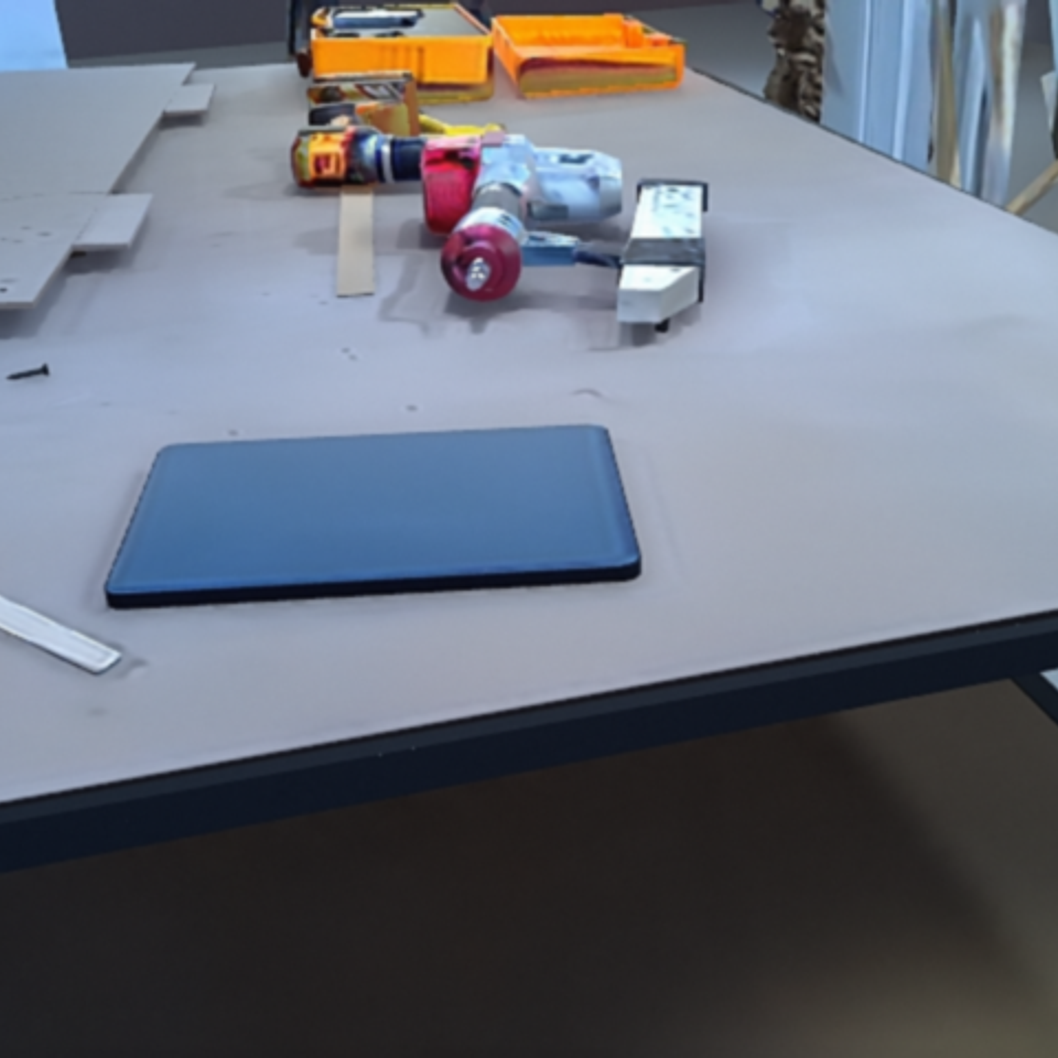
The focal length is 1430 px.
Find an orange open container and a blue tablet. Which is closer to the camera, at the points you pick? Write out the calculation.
Orange open container: at (536, 67), depth ≈ 181.0 cm
Blue tablet: at (549, 510), depth ≈ 74.3 cm
Comparison: 74.3 < 181.0
Closer to the camera: blue tablet
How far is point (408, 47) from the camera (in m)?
1.769
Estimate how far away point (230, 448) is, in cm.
82.3
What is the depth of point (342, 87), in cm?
154.0
